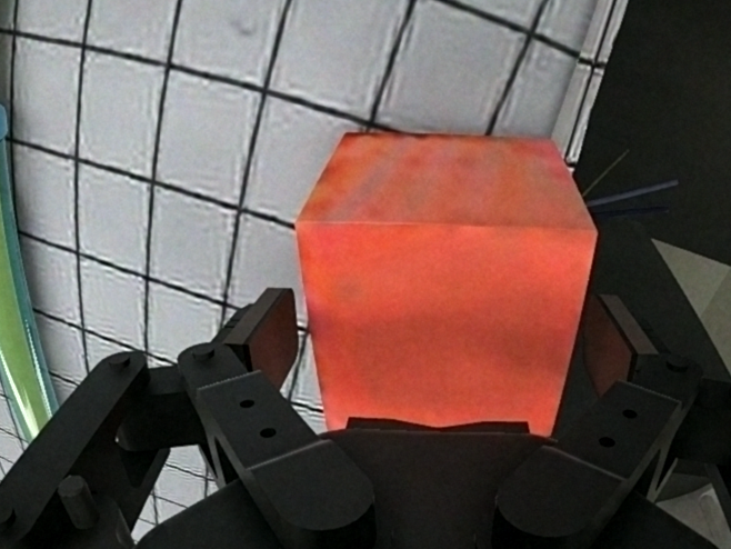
The straight-line distance between the orange red cube at (x=460, y=220) and the spot at pixel (x=61, y=521) is 0.10 meters.
Depth-wise, of the orange red cube at (x=460, y=220) and the spot at pixel (x=194, y=539), the nearer is the spot at pixel (x=194, y=539).
The z-distance from the camera to the spot at pixel (x=336, y=291) is 0.13 meters.
Between the spot at pixel (x=621, y=52) and the spot at pixel (x=443, y=501), the distance is 0.73 meters.
The distance from the spot at pixel (x=270, y=419) to the spot at pixel (x=336, y=291) is 0.05 meters.
The picture puts the spot at pixel (x=61, y=521) at a depth of 0.07 meters.
